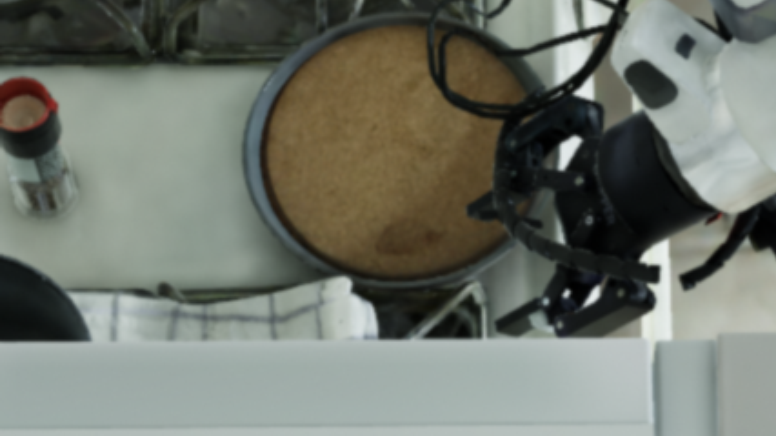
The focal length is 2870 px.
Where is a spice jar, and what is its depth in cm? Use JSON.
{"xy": [35, 135], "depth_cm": 177.9}
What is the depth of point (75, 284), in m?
1.86
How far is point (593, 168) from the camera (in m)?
1.70
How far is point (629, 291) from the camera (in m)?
1.67
